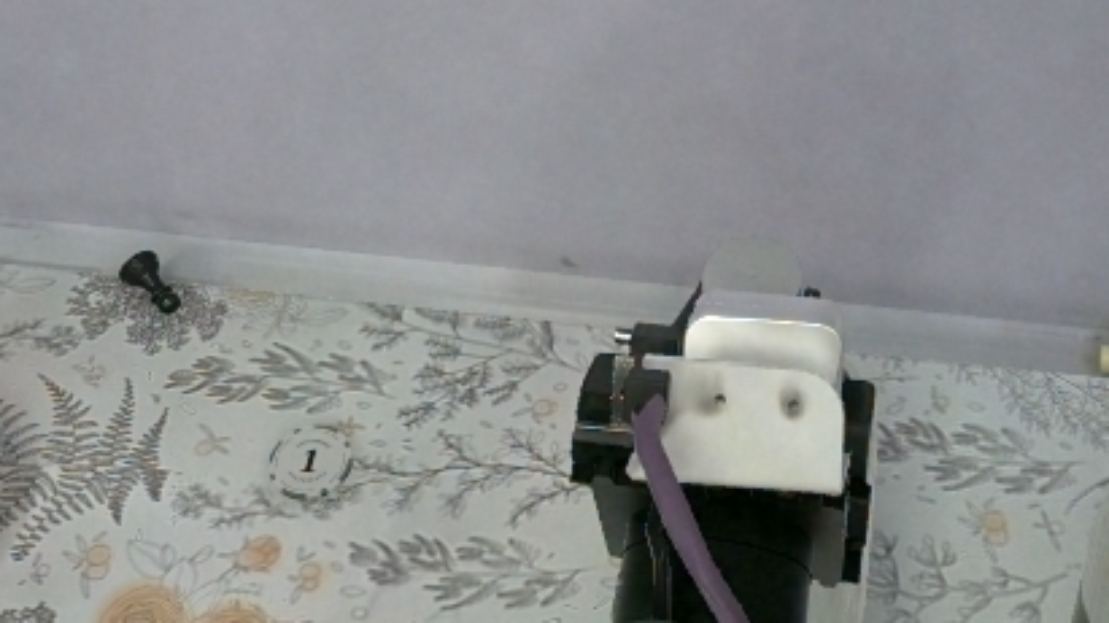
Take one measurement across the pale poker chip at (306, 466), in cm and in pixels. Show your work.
Physical span ≈ 4.0 cm
Opposite edges: (281, 493), (342, 431)
Span in the image = √((342 - 281)² + (493 - 431)²) = 87 px
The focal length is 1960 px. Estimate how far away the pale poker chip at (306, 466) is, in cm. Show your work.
Depth = focal length · physical span / span in the image = 1960 · 4.0 / 87 = 90.1 cm
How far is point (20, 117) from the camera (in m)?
0.96
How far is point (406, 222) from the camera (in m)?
1.00
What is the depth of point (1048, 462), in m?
0.94
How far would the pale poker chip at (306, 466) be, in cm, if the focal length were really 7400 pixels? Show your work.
Depth = focal length · physical span / span in the image = 7400 · 4.0 / 87 = 340.2 cm
